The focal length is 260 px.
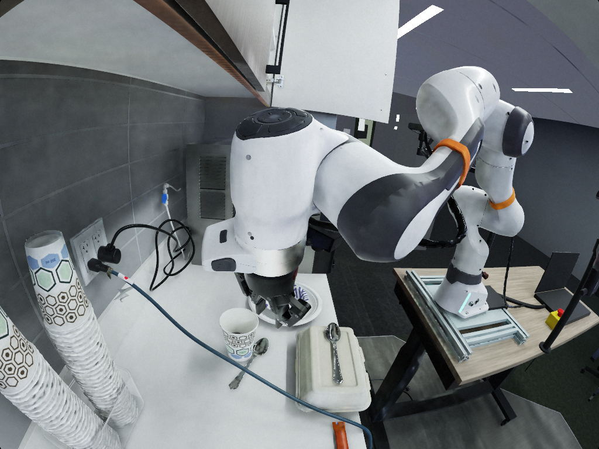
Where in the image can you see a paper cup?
(246,319)

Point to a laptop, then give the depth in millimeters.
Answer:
(561,275), 807 millimeters

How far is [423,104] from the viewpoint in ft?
1.047

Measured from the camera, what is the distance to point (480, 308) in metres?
0.696

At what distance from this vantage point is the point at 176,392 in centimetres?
43.2

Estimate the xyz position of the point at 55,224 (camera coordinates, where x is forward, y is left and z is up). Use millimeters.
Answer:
(317, 443, -1)

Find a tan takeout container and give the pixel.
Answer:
(334, 400)

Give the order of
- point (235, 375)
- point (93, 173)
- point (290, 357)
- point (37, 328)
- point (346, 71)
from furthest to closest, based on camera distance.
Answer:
point (346, 71) > point (290, 357) > point (235, 375) > point (93, 173) > point (37, 328)

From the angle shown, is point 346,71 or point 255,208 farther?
point 346,71

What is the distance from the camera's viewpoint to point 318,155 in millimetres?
250

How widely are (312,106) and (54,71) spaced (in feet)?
3.487

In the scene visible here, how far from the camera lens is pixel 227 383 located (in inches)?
19.03

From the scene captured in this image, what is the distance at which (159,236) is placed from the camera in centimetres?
80.7

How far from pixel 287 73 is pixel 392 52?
0.564m

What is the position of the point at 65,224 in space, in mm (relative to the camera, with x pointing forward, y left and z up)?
(348, 445, 1)

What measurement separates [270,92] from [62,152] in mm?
969

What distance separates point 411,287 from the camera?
907 mm

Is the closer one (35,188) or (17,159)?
(17,159)

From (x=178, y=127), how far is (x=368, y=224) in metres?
0.901

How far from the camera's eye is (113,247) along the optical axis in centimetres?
46.1
